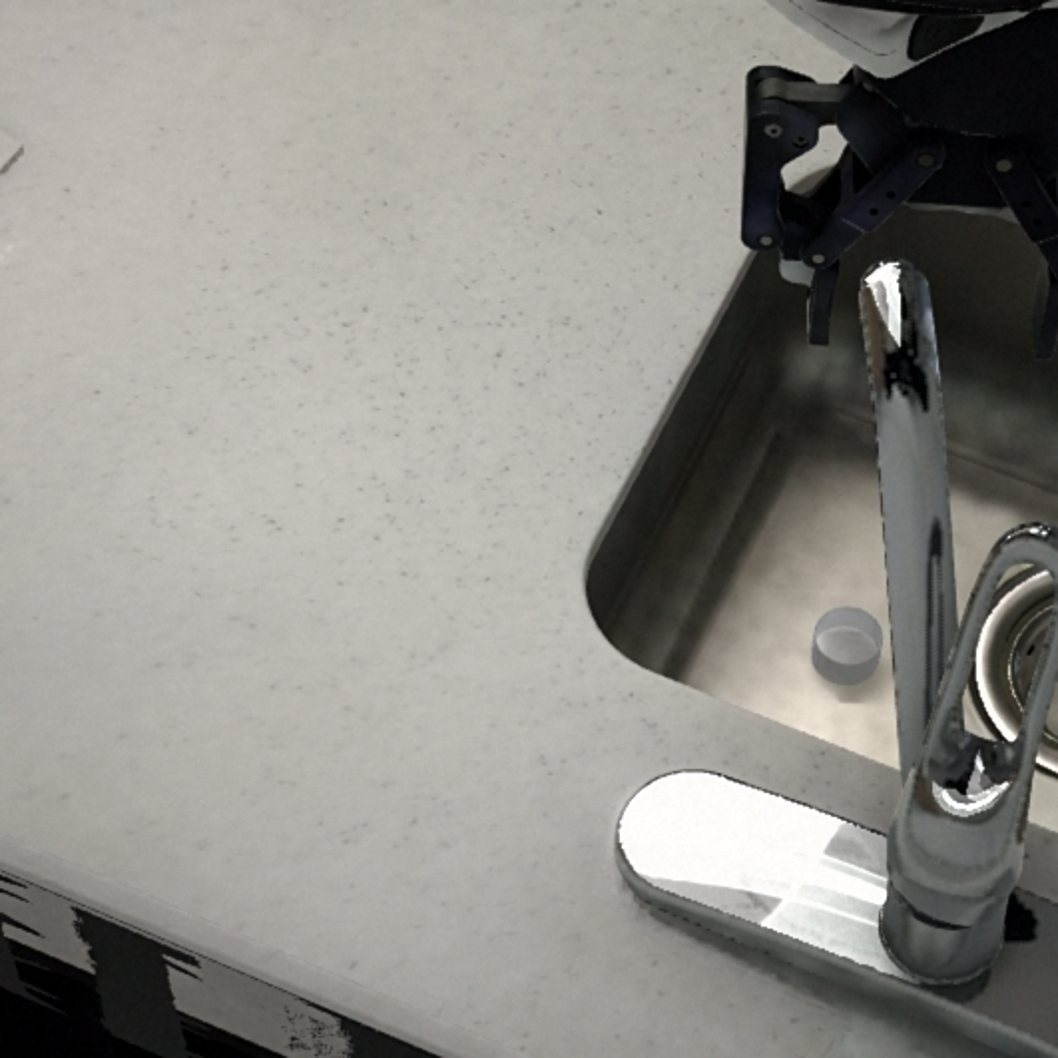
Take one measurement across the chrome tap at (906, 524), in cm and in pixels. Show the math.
Actual size: about 2.4 cm
Edges: (882, 526), (950, 521)
Size in pixels = sqrt((950 - 882)^2 + (526 - 521)^2) = 68 px
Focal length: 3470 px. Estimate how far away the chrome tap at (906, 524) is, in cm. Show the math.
Depth = focal length * actual size / size in pixels = 3470 * 2.4 / 68 = 122.5 cm
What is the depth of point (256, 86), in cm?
146.8
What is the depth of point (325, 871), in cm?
128.3
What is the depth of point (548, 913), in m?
1.276
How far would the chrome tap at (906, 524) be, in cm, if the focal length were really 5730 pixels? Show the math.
Depth = focal length * actual size / size in pixels = 5730 * 2.4 / 68 = 202.2 cm
